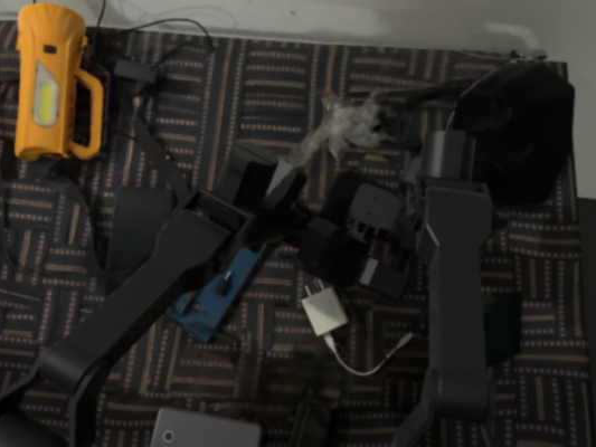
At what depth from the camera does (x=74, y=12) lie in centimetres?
83.9

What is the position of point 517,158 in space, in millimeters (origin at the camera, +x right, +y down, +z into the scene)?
(301, -90, 771)

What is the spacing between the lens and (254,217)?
0.615 meters

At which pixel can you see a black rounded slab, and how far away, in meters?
(138, 229), 0.828 meters

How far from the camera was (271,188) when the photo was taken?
0.703 meters

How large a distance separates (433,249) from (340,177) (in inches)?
12.61

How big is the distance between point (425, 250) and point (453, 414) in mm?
163

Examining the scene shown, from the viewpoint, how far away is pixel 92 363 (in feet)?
1.519

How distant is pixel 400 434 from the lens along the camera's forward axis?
1.483 ft

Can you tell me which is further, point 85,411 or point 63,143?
point 63,143

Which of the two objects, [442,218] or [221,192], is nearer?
[442,218]

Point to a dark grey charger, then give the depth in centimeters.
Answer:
[149,77], 85.4 centimeters

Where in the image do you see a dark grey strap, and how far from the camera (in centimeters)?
(45, 167), 82.3 centimeters

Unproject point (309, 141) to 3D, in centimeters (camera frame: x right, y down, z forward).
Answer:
(1.6, -12.1, 82.9)

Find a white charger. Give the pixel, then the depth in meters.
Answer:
(325, 311), 0.778 meters

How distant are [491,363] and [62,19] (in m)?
0.775

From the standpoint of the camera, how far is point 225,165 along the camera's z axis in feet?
2.066

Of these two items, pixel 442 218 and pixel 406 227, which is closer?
pixel 442 218

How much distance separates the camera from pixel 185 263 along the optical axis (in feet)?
1.838

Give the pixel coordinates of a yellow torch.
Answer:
(58, 49)

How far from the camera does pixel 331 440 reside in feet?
2.452

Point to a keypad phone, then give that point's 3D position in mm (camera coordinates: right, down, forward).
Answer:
(331, 439), at (45, 288, 748)

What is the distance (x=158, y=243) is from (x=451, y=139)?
1.063ft
